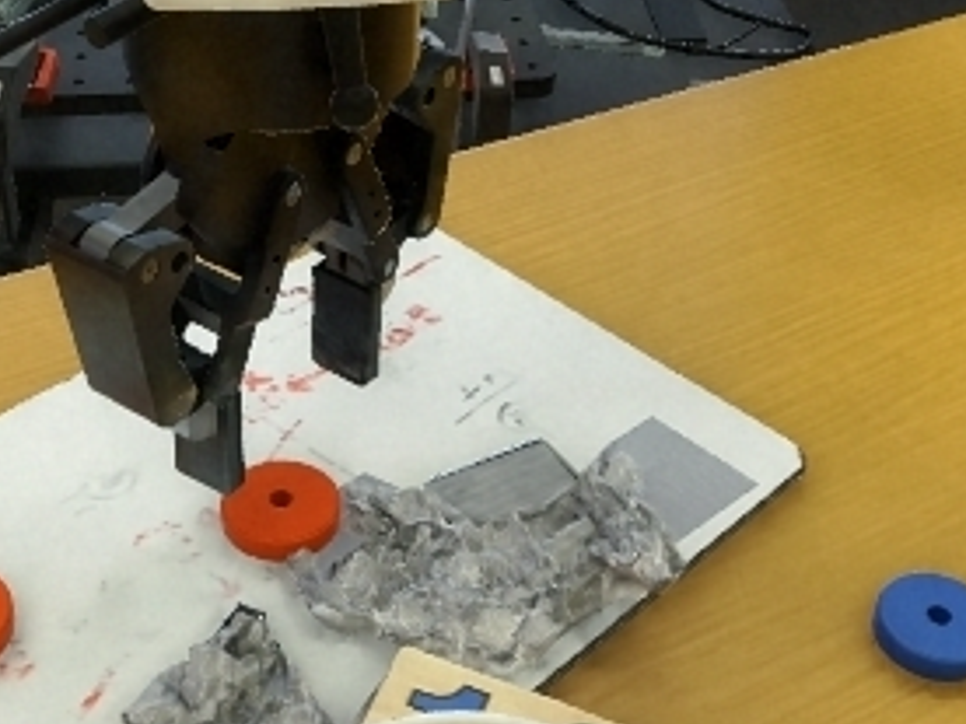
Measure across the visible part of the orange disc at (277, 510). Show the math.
True size ~ 3.6 cm
Edges: (220, 510), (338, 510)
Apparent size = 338 - 220 = 118 px
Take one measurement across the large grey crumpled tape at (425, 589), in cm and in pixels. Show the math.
True size ~ 11.2 cm
Edges: (301, 594), (675, 549)
Apparent size = sqrt((675 - 301)**2 + (594 - 549)**2) = 377 px
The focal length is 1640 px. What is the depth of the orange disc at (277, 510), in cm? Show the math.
Depth = focal length * true size / apparent size = 1640 * 3.6 / 118 = 50.0 cm
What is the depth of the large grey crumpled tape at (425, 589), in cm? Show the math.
Depth = focal length * true size / apparent size = 1640 * 11.2 / 377 = 48.7 cm
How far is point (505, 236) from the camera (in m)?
0.663
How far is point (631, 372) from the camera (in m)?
0.584
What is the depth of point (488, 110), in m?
0.765
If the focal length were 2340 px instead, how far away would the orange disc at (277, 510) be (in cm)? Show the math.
Depth = focal length * true size / apparent size = 2340 * 3.6 / 118 = 71.4 cm
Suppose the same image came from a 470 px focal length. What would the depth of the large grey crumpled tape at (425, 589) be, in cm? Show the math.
Depth = focal length * true size / apparent size = 470 * 11.2 / 377 = 14.0 cm
